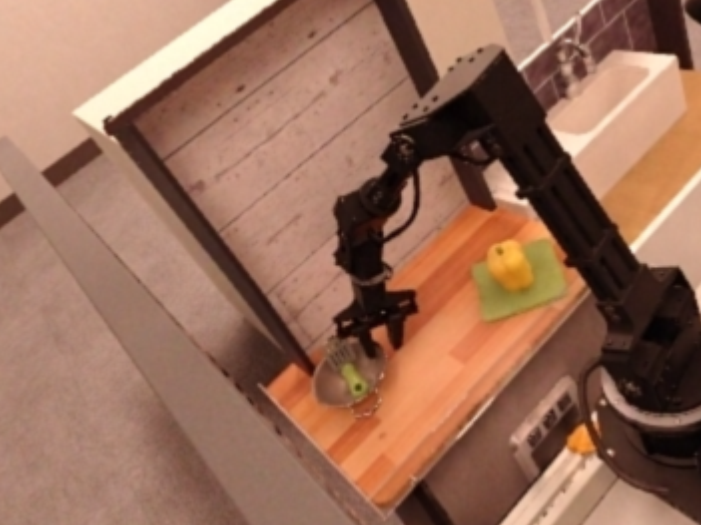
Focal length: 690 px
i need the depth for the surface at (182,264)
2380 mm
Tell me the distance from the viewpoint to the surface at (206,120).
748 mm
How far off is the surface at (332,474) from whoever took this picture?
1461 mm
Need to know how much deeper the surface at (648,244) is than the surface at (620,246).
394 mm
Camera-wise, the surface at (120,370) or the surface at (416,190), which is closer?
The surface at (416,190)
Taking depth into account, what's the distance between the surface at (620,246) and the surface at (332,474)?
1073 mm
